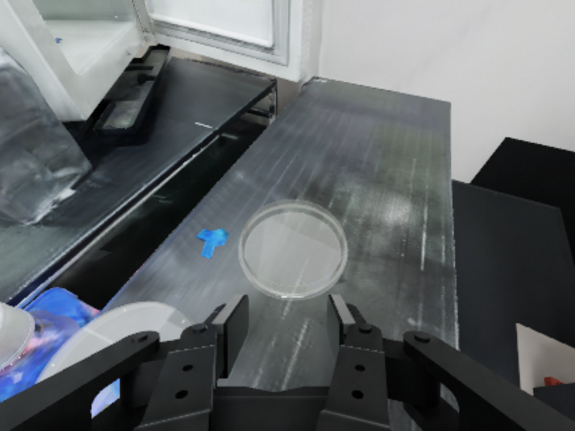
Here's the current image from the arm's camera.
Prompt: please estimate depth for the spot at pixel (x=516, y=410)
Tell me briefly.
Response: The spot at pixel (x=516, y=410) sits about 51 millimeters away.

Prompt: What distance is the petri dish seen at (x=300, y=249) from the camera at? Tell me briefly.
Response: 215 millimeters.

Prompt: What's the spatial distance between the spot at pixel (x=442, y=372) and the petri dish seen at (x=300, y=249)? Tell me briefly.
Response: Around 153 millimeters, point to point.

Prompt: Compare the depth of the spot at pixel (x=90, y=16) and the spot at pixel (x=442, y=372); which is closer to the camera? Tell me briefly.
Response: Closer: the spot at pixel (x=442, y=372)

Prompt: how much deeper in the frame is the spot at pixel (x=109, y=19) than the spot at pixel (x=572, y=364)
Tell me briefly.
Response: The gap is 153 millimeters.

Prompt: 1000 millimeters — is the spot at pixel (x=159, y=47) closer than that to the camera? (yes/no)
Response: Yes

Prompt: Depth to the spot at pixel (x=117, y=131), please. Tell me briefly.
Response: Depth: 292 millimeters.

